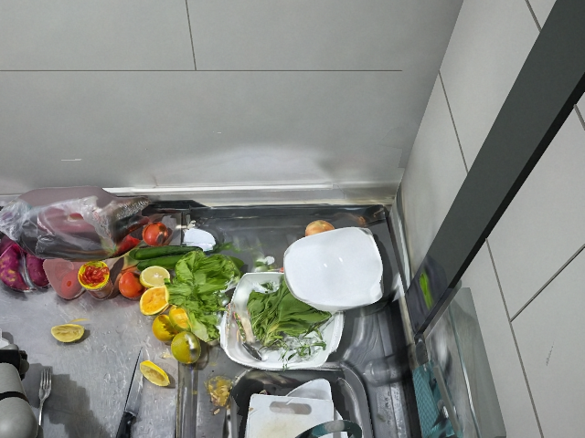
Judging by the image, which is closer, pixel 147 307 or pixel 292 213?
pixel 147 307

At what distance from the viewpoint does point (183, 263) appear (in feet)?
4.390

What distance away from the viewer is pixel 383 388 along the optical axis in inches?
50.43

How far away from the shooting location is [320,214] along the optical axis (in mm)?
1538

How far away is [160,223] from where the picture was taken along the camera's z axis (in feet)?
4.711

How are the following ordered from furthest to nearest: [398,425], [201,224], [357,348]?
[201,224]
[357,348]
[398,425]

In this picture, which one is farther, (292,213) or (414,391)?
(292,213)

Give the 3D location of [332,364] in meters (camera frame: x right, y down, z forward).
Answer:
(0.099, 0.361, 1.337)

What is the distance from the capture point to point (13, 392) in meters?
0.871

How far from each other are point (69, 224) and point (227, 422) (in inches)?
23.20

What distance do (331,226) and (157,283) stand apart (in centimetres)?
47.7

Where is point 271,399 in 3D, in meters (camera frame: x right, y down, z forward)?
(-0.052, 0.435, 1.300)

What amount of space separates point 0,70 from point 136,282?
559mm

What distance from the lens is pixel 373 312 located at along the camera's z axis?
4.544 ft

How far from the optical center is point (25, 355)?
41.81 inches

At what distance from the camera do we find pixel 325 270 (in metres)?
1.329

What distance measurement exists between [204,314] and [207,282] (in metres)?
0.080

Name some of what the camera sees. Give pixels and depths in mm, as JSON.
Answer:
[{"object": "white container", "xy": [316, 277], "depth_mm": 1317}, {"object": "silver fork", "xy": [42, 396], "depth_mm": 1224}, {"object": "purple vegetable", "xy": [15, 264], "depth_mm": 1361}, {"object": "green lettuce", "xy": [198, 270], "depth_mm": 1324}, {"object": "red tomato", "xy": [128, 282], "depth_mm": 1331}, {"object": "small white lid", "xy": [196, 239], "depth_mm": 1458}]
